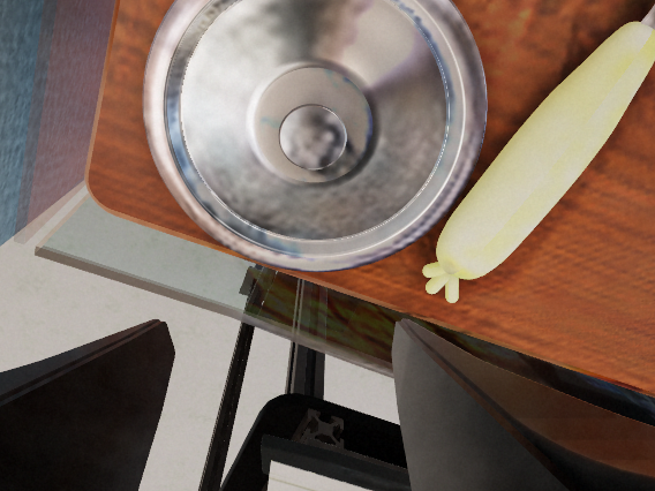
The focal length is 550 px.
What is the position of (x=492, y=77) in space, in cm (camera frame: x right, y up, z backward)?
(4.8, 4.9, -15.8)

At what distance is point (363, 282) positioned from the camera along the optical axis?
19.4 centimetres

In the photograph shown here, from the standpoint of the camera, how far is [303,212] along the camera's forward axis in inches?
7.01

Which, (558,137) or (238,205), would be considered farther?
(238,205)

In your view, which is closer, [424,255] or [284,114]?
[284,114]

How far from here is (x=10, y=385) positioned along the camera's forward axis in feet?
0.207

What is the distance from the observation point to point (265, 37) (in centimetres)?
15.1

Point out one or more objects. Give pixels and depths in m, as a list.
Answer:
- utensil (609,84): 0.144 m
- silver metal pot lid (305,127): 0.152 m

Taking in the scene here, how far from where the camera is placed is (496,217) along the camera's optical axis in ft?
0.525

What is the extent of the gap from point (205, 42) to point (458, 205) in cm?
9.2

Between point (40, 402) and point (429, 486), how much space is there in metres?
0.056

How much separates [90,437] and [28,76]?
23.9 centimetres

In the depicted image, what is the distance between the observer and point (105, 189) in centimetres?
17.8

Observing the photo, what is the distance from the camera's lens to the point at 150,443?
0.339 ft

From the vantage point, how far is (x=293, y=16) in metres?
0.149

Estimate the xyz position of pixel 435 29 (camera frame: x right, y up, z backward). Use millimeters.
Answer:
(29, 59, -148)
